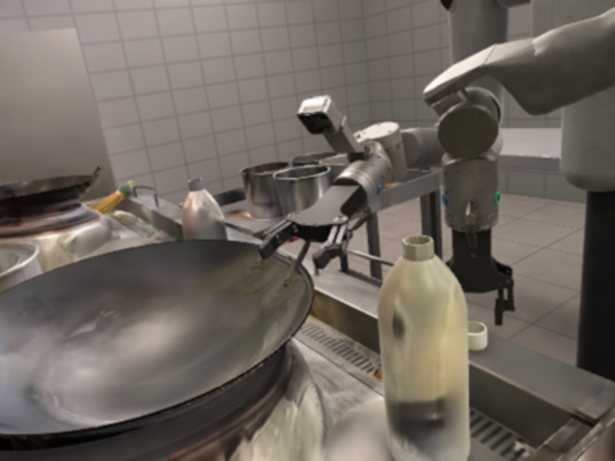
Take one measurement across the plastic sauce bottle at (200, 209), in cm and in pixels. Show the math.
Physical span: about 7.3 cm
Edge pixels: (183, 209), (220, 209)
Apparent span = 220 - 183 = 37 px
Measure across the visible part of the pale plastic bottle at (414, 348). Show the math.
Physical span: about 8.8 cm
Edge pixels: (380, 349), (467, 347)
Apparent span = sqrt((467 - 380)^2 + (349 - 347)^2) = 87 px
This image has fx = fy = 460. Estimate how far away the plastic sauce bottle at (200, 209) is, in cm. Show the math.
Distance = focal length * physical span / apparent span = 460 * 7.3 / 37 = 90.8 cm
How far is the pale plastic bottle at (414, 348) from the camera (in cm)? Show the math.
Distance = focal length * physical span / apparent span = 460 * 8.8 / 87 = 46.5 cm
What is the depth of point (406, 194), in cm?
153.5
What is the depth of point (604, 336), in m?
0.703
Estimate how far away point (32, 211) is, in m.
1.375
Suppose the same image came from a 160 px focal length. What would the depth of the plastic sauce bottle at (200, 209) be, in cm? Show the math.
Distance = focal length * physical span / apparent span = 160 * 7.3 / 37 = 31.6 cm
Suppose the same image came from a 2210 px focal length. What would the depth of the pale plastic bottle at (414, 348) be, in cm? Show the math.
Distance = focal length * physical span / apparent span = 2210 * 8.8 / 87 = 223.5 cm
